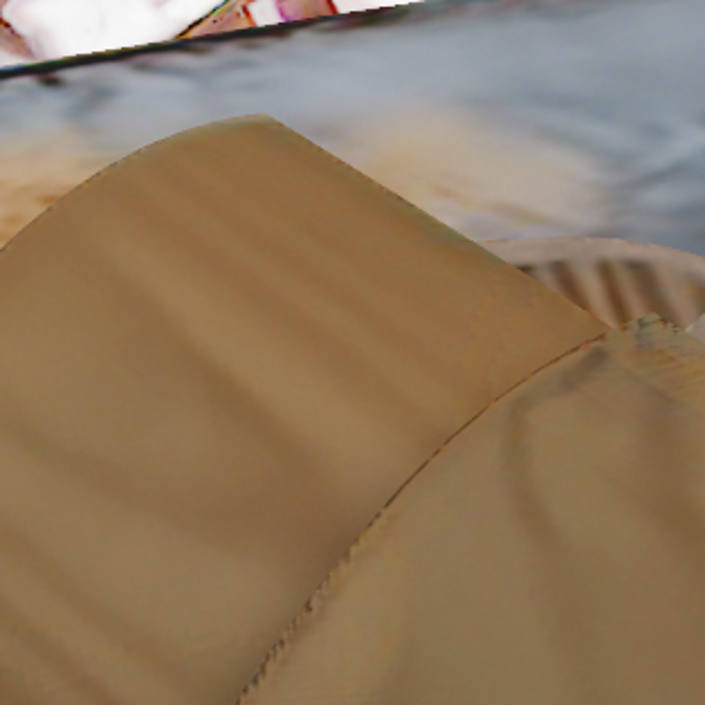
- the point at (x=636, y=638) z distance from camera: 0.252 m
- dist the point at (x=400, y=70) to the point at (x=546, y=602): 0.199 m
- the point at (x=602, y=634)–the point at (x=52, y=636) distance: 0.101 m
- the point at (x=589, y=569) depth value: 0.260 m
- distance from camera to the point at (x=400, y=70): 0.434 m
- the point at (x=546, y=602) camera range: 0.259 m
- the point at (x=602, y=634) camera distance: 0.254 m
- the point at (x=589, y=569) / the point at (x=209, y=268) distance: 0.108 m
